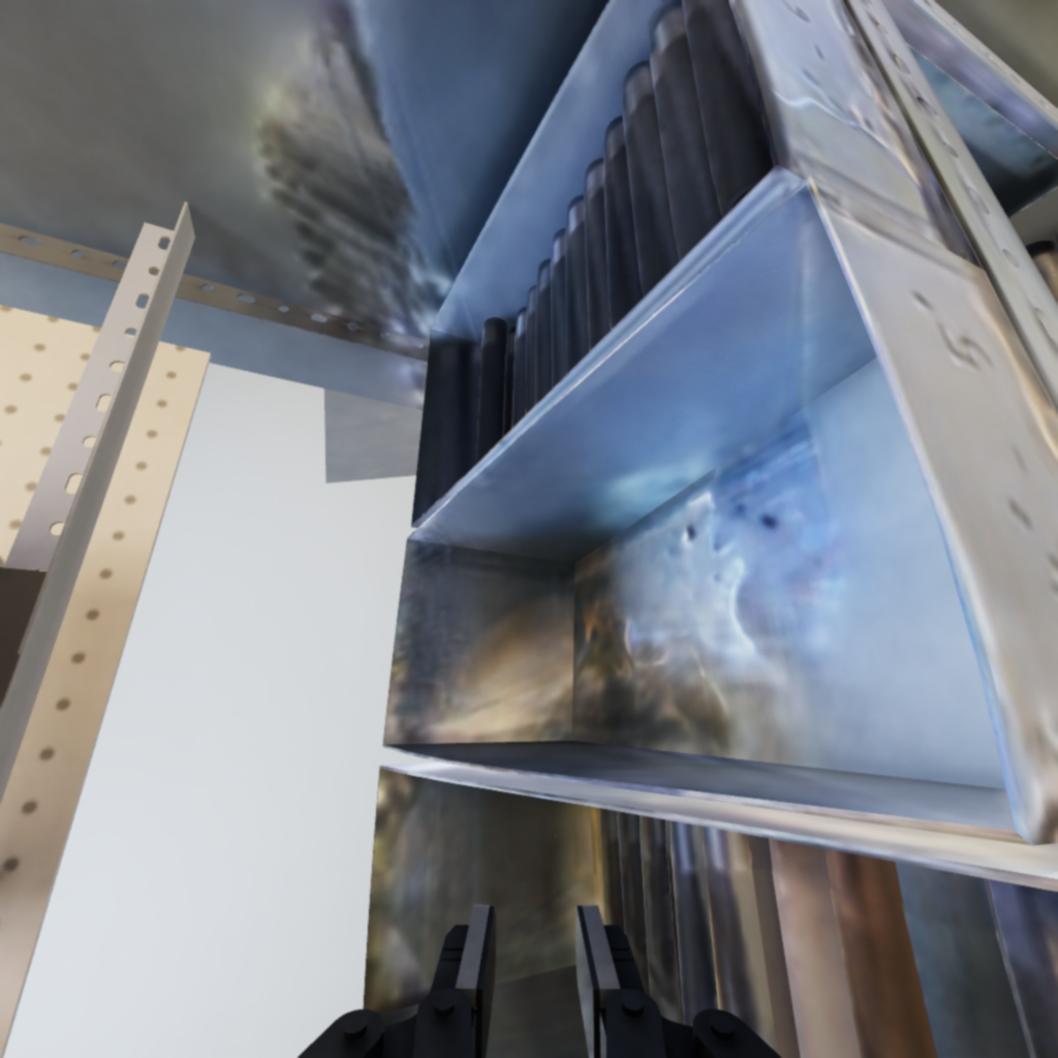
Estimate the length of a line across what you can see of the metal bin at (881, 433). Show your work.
Actual size ~ 15.6 cm
Edges: (716, 801), (802, 182)
Size in the image = sqrt((802 - 716)**2 + (801 - 182)**2) = 625 px
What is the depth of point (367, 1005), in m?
0.256
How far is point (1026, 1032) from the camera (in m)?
0.109
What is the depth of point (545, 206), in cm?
30.8
